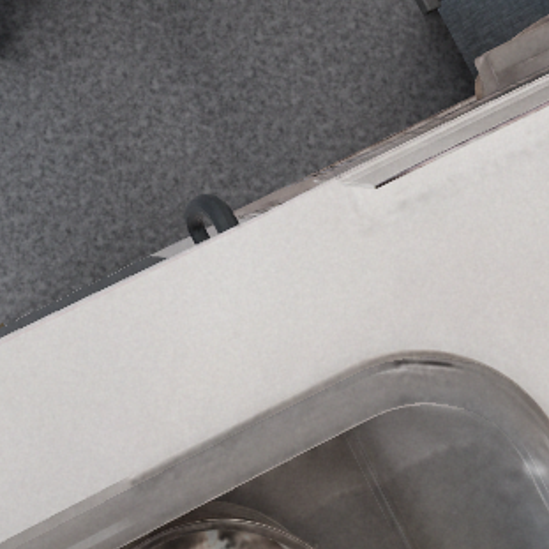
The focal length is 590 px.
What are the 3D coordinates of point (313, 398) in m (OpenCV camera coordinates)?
(0.007, 0.030, 0.161)

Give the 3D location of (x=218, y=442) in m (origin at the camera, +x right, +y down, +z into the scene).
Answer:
(-0.016, 0.041, 0.156)

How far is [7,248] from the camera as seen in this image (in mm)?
730

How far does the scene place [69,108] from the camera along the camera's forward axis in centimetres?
74.3

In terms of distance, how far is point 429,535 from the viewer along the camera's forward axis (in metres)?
0.230

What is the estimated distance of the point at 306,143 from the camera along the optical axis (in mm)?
829

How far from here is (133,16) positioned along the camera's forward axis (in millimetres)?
760

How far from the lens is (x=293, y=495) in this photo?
233 mm

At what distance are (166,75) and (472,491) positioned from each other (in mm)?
696

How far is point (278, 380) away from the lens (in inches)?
6.45

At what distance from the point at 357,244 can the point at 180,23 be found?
2.339ft

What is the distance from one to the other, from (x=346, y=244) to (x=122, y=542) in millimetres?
95

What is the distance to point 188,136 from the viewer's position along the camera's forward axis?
786 millimetres

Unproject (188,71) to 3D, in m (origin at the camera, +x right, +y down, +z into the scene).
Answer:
(-0.121, -0.280, 0.783)

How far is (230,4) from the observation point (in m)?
0.795

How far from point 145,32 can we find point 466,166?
70.1cm

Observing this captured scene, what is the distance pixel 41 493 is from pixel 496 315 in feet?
0.419
